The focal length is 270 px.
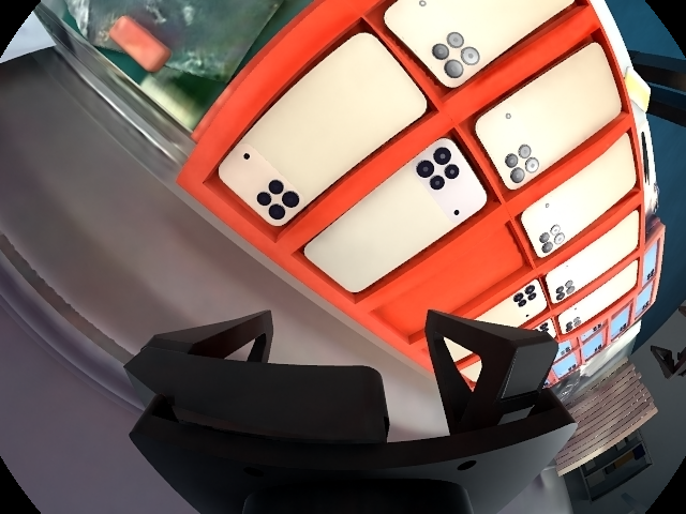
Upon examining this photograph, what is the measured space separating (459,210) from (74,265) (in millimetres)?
331

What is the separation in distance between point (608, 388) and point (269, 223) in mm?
1544

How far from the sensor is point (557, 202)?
20.8 centimetres

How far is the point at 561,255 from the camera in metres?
0.239

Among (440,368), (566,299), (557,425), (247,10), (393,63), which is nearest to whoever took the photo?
(557,425)

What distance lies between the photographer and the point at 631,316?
47.0 centimetres

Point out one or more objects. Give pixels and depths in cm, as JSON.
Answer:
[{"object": "cream phone", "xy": [334, 118], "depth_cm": 18.2}]

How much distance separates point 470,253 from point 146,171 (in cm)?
38.4

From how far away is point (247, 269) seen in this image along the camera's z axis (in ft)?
1.039

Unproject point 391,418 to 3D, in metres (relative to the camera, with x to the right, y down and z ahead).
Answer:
(0.070, 0.231, 0.340)

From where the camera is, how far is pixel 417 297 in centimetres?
29.6

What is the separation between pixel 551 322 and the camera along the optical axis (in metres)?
0.319

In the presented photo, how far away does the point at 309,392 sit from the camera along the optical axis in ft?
0.179

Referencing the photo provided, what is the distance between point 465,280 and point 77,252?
0.379 m

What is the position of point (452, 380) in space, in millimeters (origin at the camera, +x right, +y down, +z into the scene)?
(51, 57, 110)

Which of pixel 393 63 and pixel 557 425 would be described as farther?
pixel 393 63

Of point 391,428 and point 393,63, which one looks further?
point 391,428

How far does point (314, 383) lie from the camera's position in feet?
0.187
